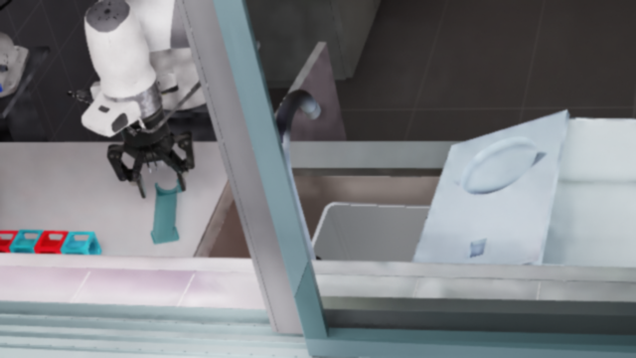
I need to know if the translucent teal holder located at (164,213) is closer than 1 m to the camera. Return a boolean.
False

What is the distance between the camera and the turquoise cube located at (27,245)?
2.19 m.

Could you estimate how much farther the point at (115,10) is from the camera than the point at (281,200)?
0.58 m.

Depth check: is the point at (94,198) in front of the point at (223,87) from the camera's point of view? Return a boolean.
False

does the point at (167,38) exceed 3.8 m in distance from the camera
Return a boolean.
False

